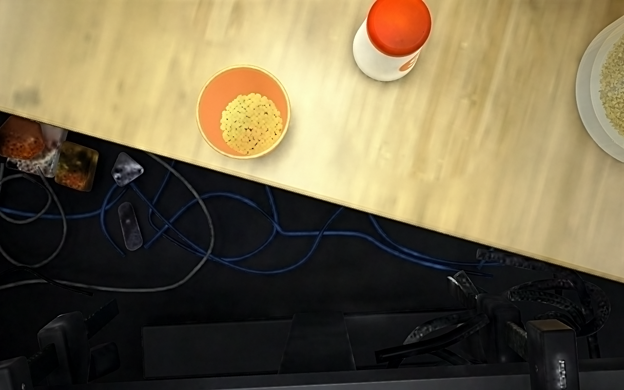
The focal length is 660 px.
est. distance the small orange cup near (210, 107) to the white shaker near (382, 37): 84 millimeters
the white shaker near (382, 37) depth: 287 millimeters
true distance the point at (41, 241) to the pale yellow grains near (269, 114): 865 millimeters
